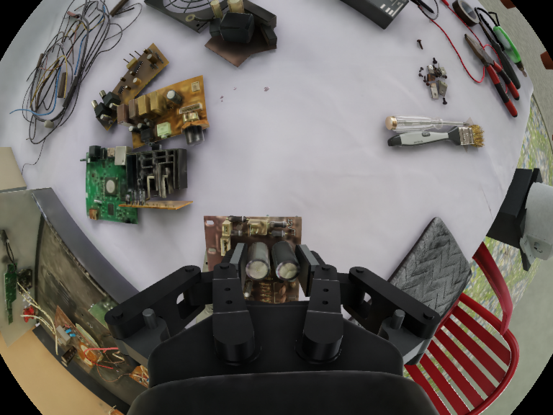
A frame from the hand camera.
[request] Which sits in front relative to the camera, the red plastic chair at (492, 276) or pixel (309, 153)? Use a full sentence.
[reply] Looking at the red plastic chair at (492, 276) and pixel (309, 153), what sits nearer the lens is pixel (309, 153).
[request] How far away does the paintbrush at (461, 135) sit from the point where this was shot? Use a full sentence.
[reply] The z-distance from the camera to the paintbrush at (461, 135) is 21.0cm.
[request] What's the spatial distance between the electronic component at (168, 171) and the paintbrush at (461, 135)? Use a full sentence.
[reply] The paintbrush at (461, 135) lies at a distance from the electronic component at (168, 171) of about 37.8cm.
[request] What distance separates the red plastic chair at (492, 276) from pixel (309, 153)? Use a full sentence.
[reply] The direct distance between the red plastic chair at (492, 276) and pixel (309, 153) works out to 58.1cm.
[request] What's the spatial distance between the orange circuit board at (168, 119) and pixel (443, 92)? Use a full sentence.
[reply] The distance from the orange circuit board at (168, 119) to pixel (443, 92) is 36.6cm.
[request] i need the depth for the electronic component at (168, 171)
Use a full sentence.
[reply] The estimated depth of the electronic component at (168, 171) from the camera is 20.9cm.
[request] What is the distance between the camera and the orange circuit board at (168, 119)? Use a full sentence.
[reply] The camera's distance to the orange circuit board at (168, 119) comes out to 21.2cm.
